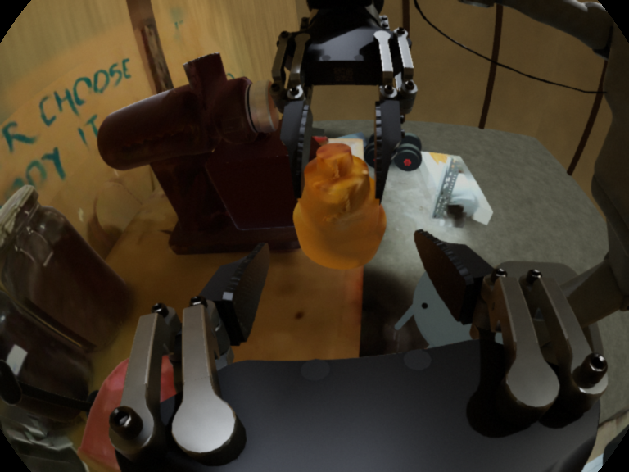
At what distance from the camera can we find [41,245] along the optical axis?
0.147 m

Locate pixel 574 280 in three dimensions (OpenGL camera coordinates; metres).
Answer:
(0.847, -0.145, -0.507)

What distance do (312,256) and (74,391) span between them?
1.102 feet

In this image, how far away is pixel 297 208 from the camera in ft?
0.495

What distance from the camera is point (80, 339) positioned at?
20.4cm

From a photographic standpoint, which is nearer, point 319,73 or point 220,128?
point 319,73

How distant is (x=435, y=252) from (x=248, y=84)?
0.791ft

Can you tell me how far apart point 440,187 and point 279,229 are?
3.947 feet

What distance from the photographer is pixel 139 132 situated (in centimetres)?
21.4

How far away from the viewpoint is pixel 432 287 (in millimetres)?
603

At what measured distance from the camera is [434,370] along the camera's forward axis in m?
0.040

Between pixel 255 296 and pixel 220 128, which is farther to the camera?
pixel 220 128

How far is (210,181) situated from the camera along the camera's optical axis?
0.297 metres

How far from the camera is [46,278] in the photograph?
15.1 cm

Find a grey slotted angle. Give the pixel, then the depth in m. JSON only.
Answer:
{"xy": [459, 222], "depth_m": 1.239}

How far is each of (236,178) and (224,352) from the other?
0.692 ft

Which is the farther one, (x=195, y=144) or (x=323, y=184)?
(x=195, y=144)

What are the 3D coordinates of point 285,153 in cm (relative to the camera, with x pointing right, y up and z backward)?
(-2.8, 8.0, -23.6)
